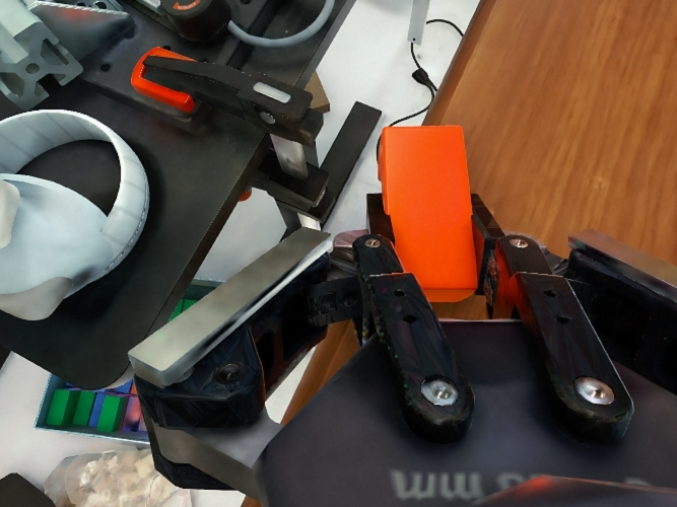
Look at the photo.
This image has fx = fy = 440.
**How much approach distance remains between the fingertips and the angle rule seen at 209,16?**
The angle rule seen at 209,16 is 10.7 centimetres ahead.

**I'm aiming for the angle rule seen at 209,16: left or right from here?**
The angle rule seen at 209,16? left.

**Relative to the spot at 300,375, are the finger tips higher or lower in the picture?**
The finger tips are higher in the picture.

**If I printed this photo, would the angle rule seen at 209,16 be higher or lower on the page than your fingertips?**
The angle rule seen at 209,16 is higher in the photo.

